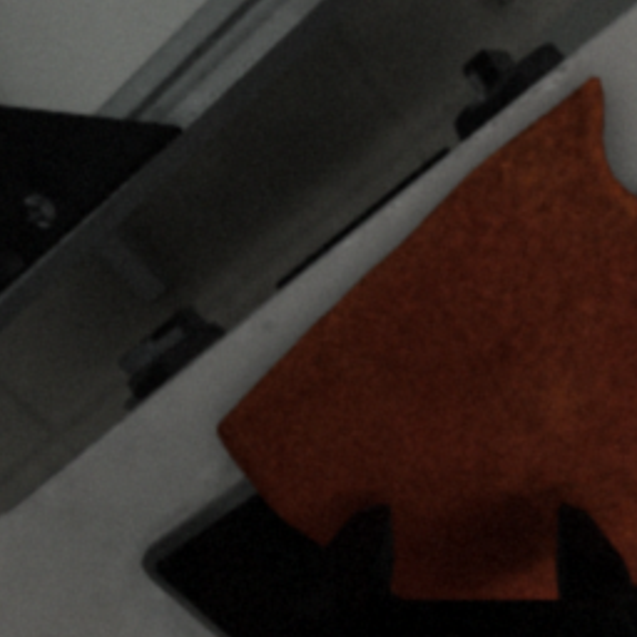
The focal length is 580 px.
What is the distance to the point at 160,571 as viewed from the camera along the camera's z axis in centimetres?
24.2

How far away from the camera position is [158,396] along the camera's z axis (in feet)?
0.77

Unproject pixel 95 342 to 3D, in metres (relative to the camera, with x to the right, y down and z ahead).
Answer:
(-0.254, 0.047, 0.853)

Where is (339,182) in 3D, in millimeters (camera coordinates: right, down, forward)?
(40, -142, 723)

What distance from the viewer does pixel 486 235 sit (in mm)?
176

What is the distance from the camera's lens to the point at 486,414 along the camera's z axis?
18.1 cm

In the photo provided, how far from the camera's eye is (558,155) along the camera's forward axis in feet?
0.55

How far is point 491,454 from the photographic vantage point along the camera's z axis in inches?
7.24

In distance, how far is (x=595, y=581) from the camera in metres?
0.12

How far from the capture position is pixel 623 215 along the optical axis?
160 millimetres

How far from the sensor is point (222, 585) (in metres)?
0.24
